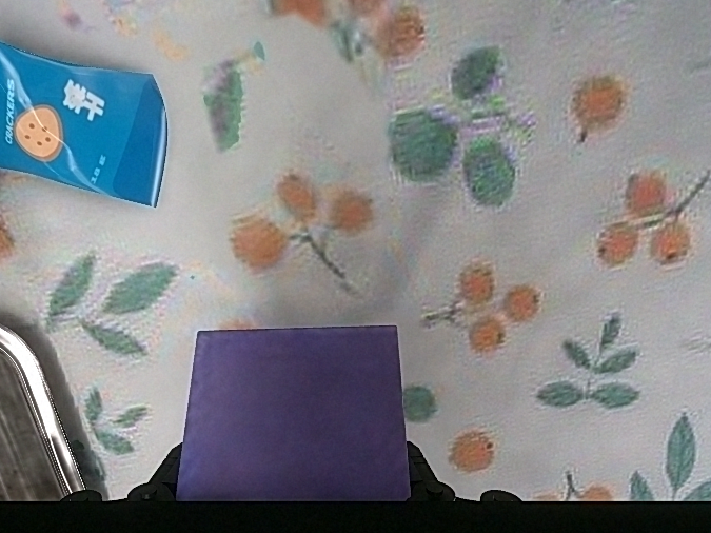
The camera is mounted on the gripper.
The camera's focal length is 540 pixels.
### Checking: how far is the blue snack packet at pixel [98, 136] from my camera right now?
239 millimeters

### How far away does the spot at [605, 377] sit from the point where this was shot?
308 millimeters

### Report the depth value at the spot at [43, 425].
259 millimeters

